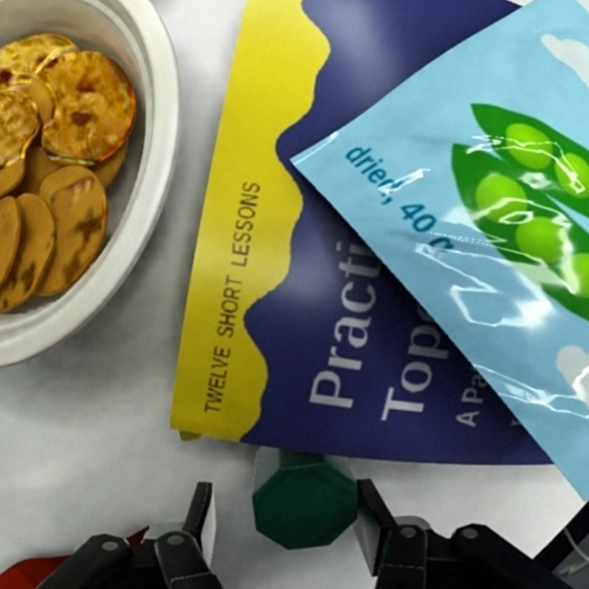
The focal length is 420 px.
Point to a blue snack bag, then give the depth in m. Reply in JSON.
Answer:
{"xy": [547, 111], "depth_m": 0.100}

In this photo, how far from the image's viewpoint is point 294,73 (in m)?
0.124

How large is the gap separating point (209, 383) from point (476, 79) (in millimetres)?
125

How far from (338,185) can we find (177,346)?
9.9 cm

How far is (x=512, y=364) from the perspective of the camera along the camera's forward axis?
0.098 m

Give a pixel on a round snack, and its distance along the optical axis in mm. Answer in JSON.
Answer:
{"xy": [76, 94], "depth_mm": 134}

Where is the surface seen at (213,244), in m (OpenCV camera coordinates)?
(-0.025, -0.015, 0.126)

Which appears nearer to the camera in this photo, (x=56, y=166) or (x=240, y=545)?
(x=56, y=166)

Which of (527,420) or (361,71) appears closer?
(527,420)

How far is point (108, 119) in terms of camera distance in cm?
13.9

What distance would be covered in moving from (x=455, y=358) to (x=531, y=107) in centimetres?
8.3

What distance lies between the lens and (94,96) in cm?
13.7

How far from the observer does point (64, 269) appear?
0.420 feet

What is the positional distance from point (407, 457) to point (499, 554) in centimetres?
5.1

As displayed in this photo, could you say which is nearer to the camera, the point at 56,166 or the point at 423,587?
the point at 423,587

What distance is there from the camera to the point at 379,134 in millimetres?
118

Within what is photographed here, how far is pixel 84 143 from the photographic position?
13.7cm

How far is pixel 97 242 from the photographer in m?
0.128

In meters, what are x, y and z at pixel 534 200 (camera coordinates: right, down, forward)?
(0.063, -0.023, 0.096)
